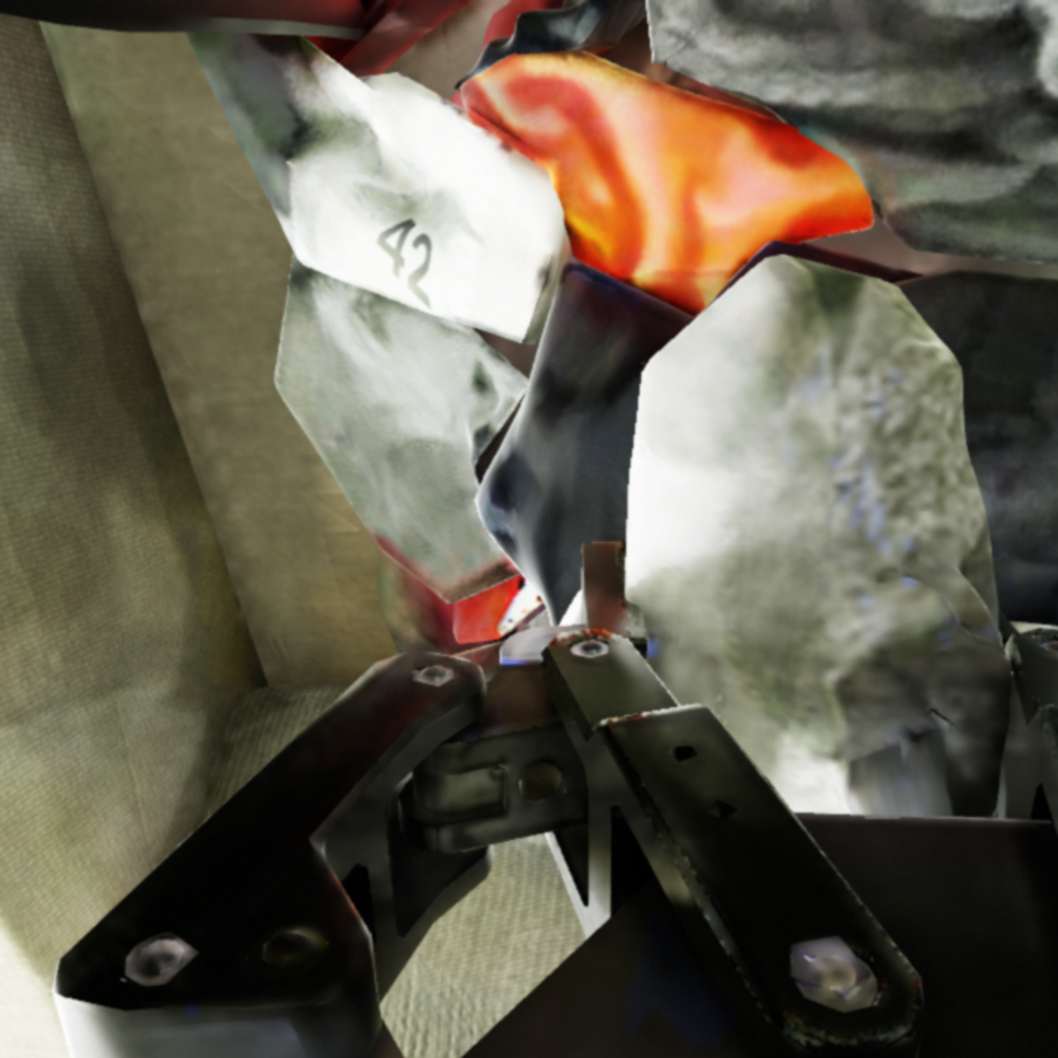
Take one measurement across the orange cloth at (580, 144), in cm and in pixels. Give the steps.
Actual span ≈ 13.2 cm
Edge pixels: (460, 87), (793, 245)
Apparent span = √((793 - 460)² + (245 - 87)²) = 369 px
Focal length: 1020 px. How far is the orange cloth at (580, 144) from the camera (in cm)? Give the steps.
Distance = focal length · actual span / apparent span = 1020 · 13.2 / 369 = 36.5 cm
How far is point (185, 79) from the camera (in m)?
0.486
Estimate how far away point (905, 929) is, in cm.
8.1
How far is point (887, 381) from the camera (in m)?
0.121
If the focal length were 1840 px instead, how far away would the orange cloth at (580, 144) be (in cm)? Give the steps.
Distance = focal length · actual span / apparent span = 1840 · 13.2 / 369 = 65.8 cm
